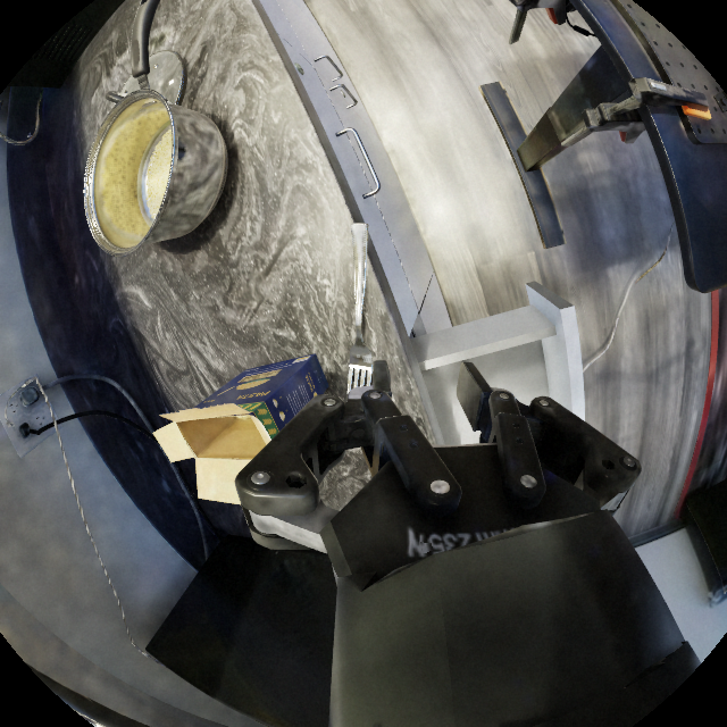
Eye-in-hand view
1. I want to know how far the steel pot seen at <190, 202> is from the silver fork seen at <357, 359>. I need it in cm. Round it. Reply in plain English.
About 24 centimeters apart.
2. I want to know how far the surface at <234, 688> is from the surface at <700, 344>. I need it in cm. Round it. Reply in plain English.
About 191 centimeters apart.
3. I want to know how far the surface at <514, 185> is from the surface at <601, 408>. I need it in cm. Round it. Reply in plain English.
About 101 centimeters apart.
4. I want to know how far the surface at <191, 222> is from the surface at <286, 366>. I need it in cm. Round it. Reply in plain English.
About 19 centimeters apart.
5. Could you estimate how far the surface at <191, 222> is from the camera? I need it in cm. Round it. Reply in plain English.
About 27 centimeters from the camera.
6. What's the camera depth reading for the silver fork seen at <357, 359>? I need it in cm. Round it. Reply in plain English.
The depth is 32 centimeters.
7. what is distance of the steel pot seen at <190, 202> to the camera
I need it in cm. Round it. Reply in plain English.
Depth: 24 centimeters.
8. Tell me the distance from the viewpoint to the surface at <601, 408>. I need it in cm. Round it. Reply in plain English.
Its depth is about 110 centimeters.
